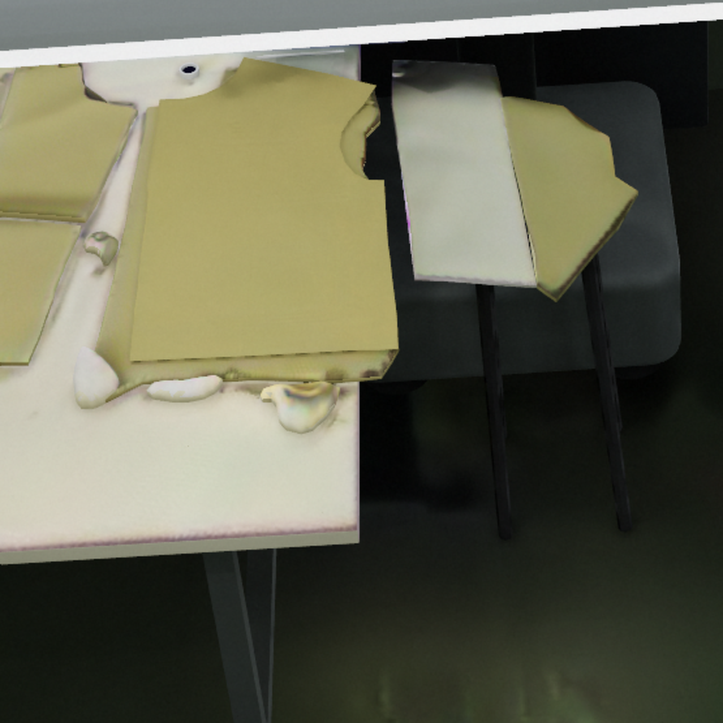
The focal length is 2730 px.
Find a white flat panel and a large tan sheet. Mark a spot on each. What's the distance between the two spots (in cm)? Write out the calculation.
White flat panel: pixel (446, 145), depth ≈ 423.3 cm
Large tan sheet: pixel (280, 250), depth ≈ 392.3 cm
Difference across the image ≈ 29.2 cm
Depth difference = 423.3 − 392.3 = 31.0 cm
Distance = √(difference across the image² + depth difference²) = √(29.2² + 31.0²) = 42.6 cm
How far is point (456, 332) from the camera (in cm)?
467.2
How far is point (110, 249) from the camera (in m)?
3.951
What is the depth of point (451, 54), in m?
5.184
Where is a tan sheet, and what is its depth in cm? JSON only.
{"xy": [584, 198], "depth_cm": 418.1}
